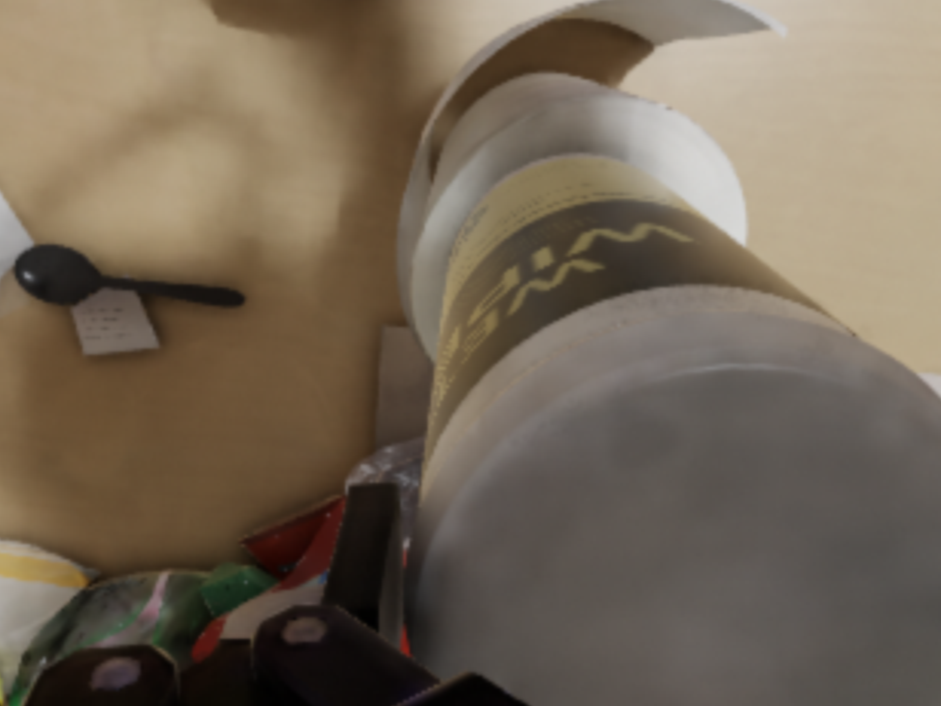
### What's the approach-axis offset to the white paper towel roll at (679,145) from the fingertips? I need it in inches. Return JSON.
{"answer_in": 6.9}

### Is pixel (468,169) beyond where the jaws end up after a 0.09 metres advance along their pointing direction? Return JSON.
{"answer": true}

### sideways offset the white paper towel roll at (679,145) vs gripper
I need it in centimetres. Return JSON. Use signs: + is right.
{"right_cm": 3.4}

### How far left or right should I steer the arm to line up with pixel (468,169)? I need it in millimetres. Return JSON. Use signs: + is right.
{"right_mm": -34}

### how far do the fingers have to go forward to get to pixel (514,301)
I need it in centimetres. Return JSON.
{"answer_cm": 1.6}

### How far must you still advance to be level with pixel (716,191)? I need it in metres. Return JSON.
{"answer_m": 0.176}

